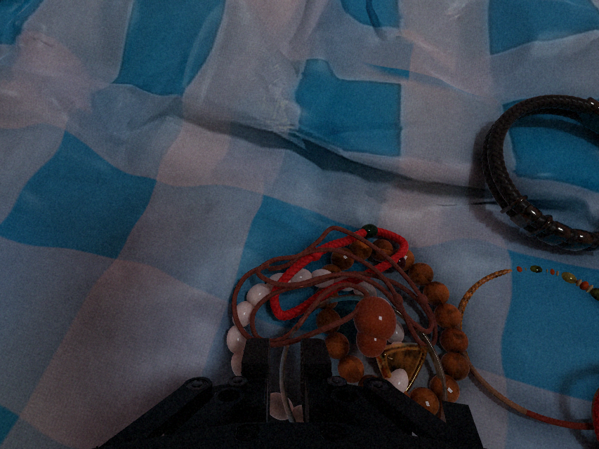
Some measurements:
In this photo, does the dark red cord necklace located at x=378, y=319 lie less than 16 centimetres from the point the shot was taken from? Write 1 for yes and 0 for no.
1
